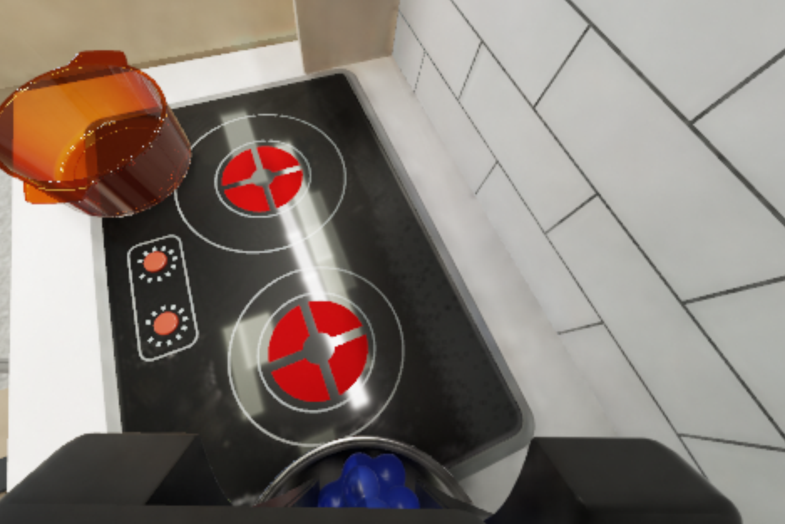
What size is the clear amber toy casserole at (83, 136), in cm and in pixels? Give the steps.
Physical span ≈ 9.0 cm
Edge pixels: (47, 72), (128, 215)
Apparent span = √((128 - 47)² + (215 - 72)²) = 164 px
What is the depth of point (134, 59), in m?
0.236
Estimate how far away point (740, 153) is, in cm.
8.7
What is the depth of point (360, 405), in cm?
15.5
